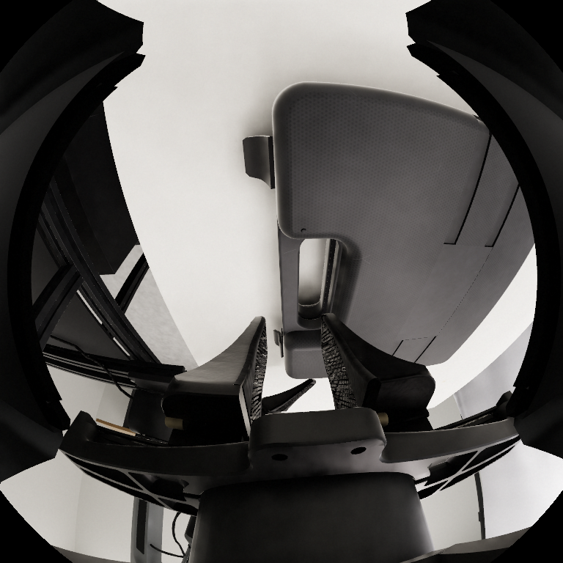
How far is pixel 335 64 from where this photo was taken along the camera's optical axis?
0.101m

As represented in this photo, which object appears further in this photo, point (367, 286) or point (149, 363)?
point (149, 363)

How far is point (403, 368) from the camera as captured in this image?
6.2 centimetres

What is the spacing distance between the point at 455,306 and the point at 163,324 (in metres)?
1.712

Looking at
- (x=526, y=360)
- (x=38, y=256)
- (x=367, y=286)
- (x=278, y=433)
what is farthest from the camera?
(x=38, y=256)

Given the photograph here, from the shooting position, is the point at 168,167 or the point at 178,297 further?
the point at 178,297

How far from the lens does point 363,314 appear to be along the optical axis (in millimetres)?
172

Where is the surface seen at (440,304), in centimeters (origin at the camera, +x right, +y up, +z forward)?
(13.0, -1.9, 16.7)

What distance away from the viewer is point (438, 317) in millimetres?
179

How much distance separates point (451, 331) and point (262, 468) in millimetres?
241

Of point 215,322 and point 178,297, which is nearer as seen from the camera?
point 178,297

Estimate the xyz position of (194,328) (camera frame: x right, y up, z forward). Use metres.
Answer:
(-0.106, -0.058, 0.278)

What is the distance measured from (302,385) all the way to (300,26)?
35.0 cm

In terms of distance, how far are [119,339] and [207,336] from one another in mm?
207

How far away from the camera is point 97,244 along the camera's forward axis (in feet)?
1.462

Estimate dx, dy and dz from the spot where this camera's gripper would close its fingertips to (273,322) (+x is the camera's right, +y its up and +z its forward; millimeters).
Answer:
(-16, -20, 140)

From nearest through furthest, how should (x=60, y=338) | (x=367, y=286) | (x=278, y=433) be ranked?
(x=278, y=433) → (x=367, y=286) → (x=60, y=338)

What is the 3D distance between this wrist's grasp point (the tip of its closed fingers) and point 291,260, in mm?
49

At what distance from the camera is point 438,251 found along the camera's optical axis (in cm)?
12.9

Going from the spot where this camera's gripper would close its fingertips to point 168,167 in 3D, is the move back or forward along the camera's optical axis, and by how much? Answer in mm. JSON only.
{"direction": "forward", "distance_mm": 19}

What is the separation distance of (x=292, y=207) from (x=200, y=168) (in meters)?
0.084

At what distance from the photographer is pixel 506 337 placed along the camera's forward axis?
33.0cm

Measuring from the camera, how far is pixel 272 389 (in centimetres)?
41.0

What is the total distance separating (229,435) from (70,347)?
0.585 metres

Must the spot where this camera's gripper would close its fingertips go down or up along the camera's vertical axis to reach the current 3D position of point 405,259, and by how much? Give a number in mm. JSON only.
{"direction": "up", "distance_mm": 40}

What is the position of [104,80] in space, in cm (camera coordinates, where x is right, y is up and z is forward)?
(-1.1, 1.2, 0.8)

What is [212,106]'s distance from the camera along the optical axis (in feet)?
0.393
